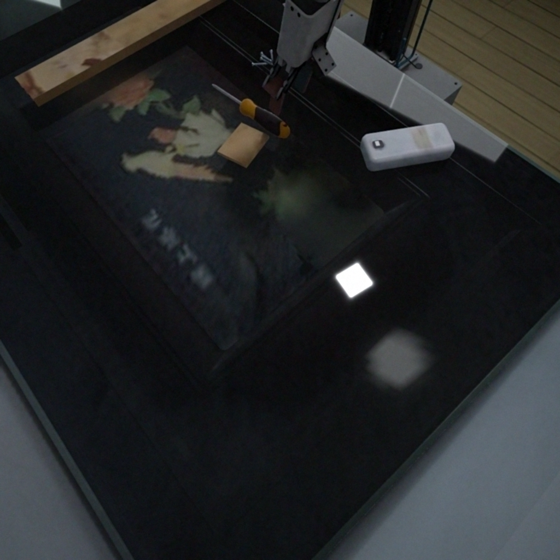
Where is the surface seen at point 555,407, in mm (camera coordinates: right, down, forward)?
(267, 124, 351)

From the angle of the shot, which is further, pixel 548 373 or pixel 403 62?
pixel 403 62

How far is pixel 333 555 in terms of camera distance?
48.8 cm

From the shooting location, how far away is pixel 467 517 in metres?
0.320

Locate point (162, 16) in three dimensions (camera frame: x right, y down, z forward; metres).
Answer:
(-0.251, -0.561, 0.773)

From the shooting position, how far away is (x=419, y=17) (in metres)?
2.041

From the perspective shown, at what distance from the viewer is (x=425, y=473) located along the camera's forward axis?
0.468 m

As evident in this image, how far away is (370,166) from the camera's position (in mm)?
623

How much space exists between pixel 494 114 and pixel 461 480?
1.920 metres

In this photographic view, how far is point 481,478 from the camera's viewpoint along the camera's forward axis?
35.3 cm

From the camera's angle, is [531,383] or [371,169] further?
[371,169]

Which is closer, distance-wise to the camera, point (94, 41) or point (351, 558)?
point (351, 558)

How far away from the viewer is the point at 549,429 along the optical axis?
33.0cm

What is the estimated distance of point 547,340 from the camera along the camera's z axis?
0.507m

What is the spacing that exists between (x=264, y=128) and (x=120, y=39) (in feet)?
1.246

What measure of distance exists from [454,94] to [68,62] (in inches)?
48.49

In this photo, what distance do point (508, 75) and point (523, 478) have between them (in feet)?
7.226
